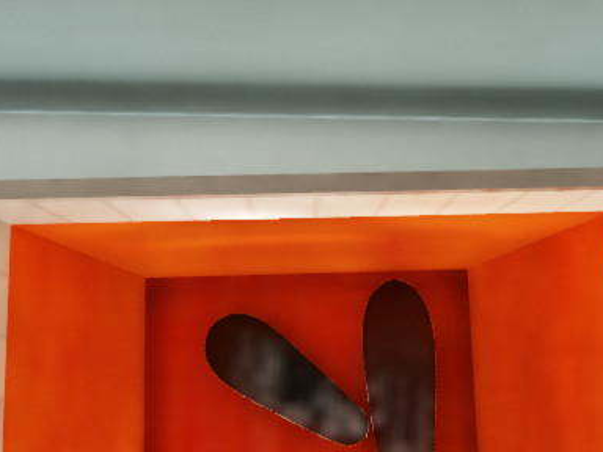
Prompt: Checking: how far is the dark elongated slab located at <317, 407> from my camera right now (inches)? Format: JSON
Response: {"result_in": 6.0}

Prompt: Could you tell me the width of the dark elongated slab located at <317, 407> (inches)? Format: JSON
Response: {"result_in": 0.5}

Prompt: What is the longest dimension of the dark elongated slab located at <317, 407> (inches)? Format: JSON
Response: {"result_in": 1.5}

